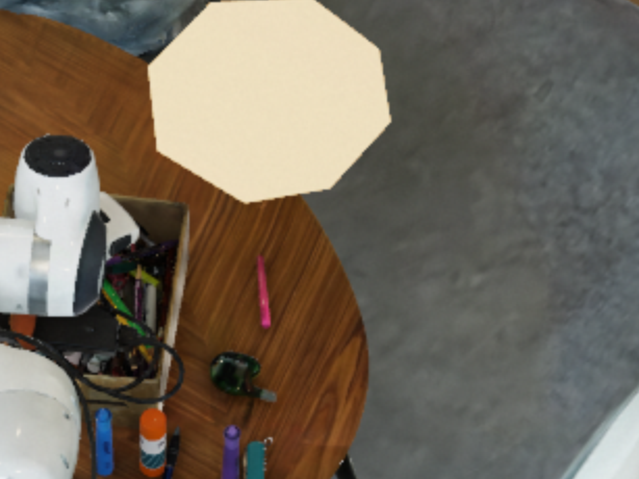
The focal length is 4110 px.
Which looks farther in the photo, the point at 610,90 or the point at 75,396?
the point at 610,90

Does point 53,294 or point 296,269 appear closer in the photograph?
point 53,294

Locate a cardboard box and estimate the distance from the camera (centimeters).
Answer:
(161, 219), 454.3 centimeters

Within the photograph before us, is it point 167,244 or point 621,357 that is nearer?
point 167,244

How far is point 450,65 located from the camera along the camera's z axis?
531.0 cm

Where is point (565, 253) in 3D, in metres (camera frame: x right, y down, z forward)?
(0.310, 0.017, 5.190)

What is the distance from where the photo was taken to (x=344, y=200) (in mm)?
5198

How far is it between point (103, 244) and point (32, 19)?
696 millimetres

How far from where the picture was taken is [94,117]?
4.699 meters

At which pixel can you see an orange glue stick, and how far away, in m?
[157, 455], 4.412 m

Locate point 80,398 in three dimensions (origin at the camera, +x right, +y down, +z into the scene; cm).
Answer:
(-23.0, 15.3, 395.0)

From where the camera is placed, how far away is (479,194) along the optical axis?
205.35 inches

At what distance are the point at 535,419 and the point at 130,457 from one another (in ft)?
2.491

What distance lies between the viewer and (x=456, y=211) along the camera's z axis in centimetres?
520.5

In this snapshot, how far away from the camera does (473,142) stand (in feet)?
17.213

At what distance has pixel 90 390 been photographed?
4414 millimetres

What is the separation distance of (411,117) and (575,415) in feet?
1.540

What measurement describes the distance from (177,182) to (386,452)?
1.822 feet

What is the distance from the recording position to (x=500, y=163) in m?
5.238
